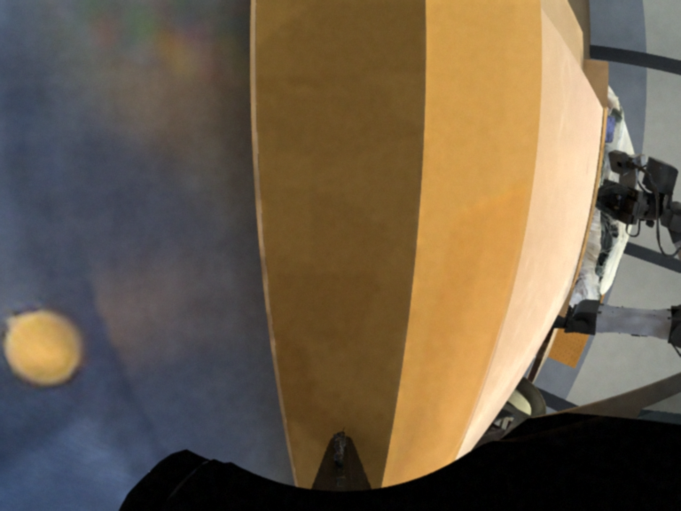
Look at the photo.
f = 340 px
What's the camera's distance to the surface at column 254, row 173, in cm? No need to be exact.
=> Approximately 9 centimetres
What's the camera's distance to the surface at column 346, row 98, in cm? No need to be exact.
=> Approximately 7 centimetres
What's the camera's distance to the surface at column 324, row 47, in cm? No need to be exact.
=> Approximately 6 centimetres
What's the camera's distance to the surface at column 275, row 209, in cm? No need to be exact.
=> Approximately 9 centimetres
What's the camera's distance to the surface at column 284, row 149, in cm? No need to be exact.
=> Approximately 8 centimetres
